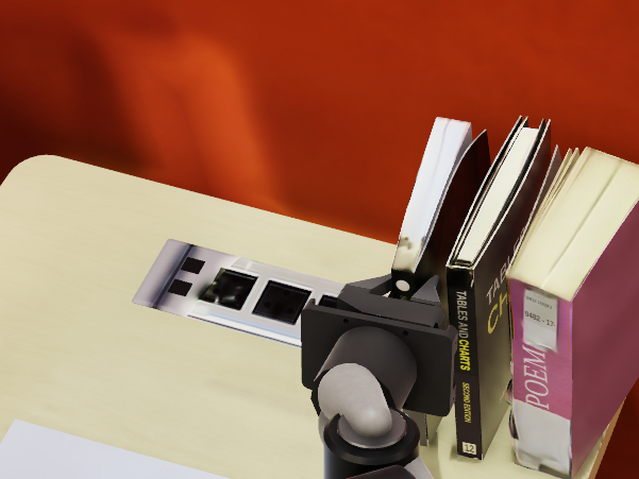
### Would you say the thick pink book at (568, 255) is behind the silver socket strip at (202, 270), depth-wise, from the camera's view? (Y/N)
N

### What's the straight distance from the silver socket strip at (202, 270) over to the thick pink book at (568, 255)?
about 0.37 m

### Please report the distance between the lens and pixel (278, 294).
about 1.57 m

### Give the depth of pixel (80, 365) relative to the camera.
about 1.54 m

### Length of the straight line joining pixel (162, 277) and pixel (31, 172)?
about 0.17 m

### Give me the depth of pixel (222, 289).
about 1.58 m

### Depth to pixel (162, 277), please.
about 1.59 m

